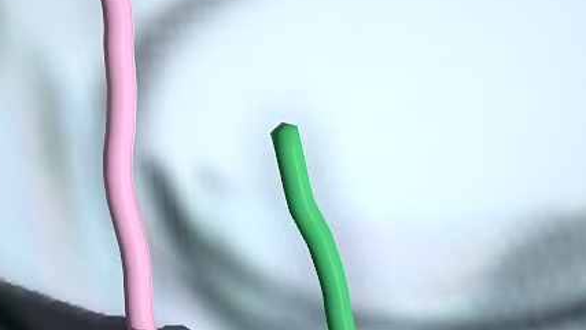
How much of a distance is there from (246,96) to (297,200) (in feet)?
0.045

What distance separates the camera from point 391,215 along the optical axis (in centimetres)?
10.0

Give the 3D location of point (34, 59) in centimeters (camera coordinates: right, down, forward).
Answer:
(-2.8, -1.1, 9.7)

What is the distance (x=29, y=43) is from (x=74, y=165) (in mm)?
14

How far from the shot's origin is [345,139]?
0.098 meters

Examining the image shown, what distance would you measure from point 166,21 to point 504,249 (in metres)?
0.046

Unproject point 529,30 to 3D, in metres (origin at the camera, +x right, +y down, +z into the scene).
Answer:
(0.026, -0.015, 0.096)

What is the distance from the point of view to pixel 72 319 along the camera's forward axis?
0.334 ft

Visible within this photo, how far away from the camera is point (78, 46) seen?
9.6cm

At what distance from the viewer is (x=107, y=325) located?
10.2 cm

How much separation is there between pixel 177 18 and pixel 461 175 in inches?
1.43

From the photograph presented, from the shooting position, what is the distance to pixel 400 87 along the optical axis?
97mm

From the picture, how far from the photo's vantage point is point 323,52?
9.6 cm

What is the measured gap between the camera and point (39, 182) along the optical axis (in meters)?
0.099
